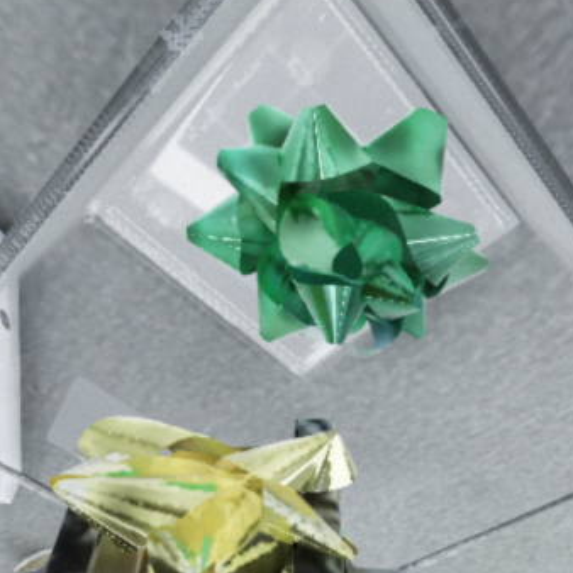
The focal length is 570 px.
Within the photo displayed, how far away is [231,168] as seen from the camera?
12.7 cm

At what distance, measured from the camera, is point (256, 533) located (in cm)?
7.3

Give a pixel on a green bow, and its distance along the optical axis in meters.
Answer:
[358, 260], 0.144 meters

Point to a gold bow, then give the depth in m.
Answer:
(199, 545), 0.065 m

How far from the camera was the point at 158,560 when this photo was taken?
63mm

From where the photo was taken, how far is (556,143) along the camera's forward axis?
146mm
